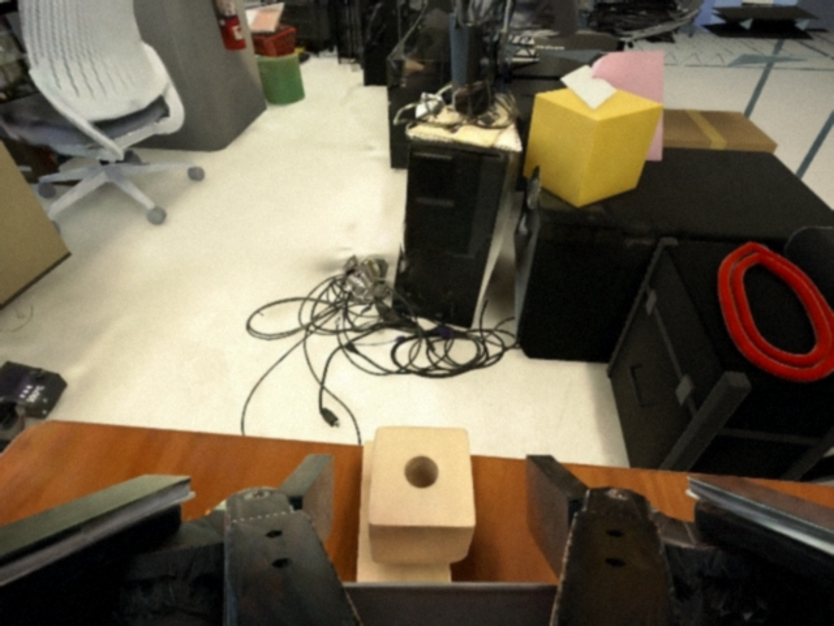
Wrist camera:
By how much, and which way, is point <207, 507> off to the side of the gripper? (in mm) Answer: left by 81
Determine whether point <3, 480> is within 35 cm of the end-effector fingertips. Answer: yes
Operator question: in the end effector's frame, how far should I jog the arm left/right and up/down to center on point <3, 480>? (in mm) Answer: left by 163, then down by 11
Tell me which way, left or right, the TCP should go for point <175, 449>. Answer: left
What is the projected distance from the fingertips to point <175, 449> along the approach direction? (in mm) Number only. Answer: 49
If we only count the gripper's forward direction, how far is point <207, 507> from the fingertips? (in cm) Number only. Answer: 3.2
